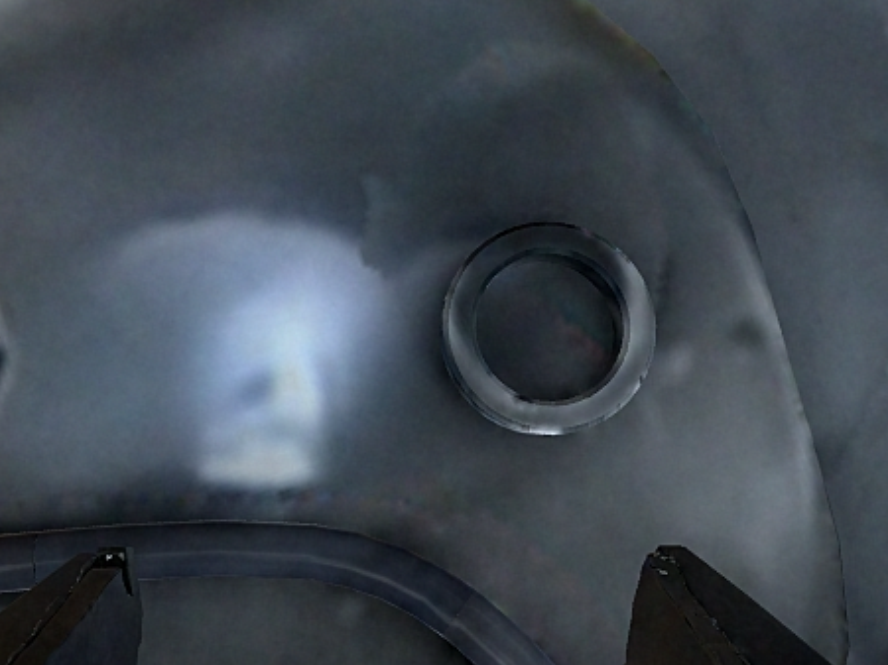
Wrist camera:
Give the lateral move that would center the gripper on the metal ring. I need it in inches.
Right 0.7 inches
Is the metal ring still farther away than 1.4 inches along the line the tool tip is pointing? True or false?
True
